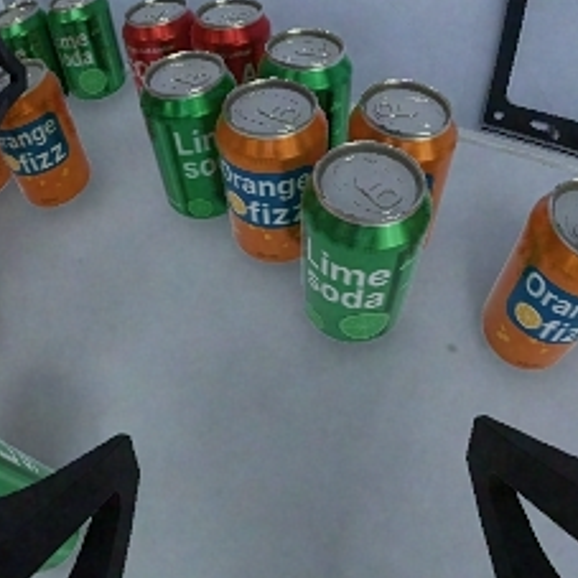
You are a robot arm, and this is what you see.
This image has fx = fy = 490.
[request] Need to know if pixel column 225, row 39 is further from the camera than pixel column 263, row 105. (yes/no)
[reply] yes
[request] How far does the camera sit from pixel column 260, row 240? (Unit: mm)
[reply] 309 mm
[request] Can you tell if pixel column 299, row 133 is more than 500 mm away from the camera? (yes/no)
[reply] no
[request] Judging from the image, how far is pixel column 225, row 39 from the green can located at column 375, row 187? (Unit: mm)
[reply] 190 mm
[request] please estimate depth for the green can located at column 375, row 187
(Unit: mm)
[reply] 222 mm
